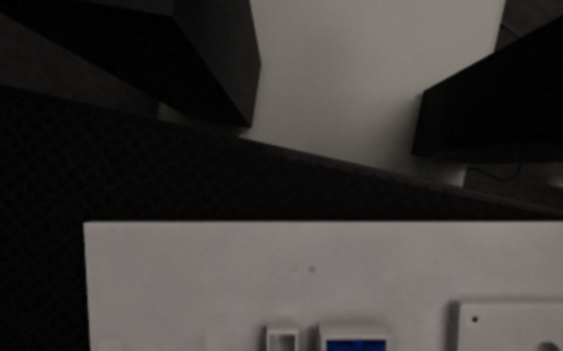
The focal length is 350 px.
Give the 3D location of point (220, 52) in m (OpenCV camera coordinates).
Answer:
(-0.061, -0.122, 0.366)

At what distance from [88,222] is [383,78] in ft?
2.33

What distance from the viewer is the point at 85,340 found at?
219 millimetres

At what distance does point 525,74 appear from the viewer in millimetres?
445

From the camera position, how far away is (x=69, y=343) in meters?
0.22

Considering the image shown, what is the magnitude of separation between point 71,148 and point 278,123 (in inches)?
23.34

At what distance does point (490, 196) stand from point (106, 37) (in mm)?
300

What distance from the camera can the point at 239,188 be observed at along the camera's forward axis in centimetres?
21.7

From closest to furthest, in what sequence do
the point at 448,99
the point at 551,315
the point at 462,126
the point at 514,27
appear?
the point at 551,315 → the point at 462,126 → the point at 448,99 → the point at 514,27

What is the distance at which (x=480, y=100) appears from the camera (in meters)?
0.54

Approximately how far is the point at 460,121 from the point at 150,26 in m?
0.52

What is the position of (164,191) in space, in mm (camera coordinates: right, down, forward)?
(-72, 10, 217)

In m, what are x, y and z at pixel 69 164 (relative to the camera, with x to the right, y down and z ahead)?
(-0.129, -0.006, 0.217)

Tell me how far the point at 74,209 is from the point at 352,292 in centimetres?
17.9

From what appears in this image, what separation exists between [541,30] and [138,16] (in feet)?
1.50

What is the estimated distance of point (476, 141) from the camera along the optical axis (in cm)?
52.8

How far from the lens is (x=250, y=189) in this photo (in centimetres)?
21.7

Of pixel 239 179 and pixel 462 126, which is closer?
pixel 239 179

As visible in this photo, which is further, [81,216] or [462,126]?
[462,126]

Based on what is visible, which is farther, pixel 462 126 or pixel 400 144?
pixel 400 144

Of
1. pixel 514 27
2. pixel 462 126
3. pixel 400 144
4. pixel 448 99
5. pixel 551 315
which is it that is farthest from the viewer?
pixel 514 27

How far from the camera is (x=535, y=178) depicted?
1126 millimetres

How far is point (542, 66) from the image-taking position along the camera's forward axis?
0.42m
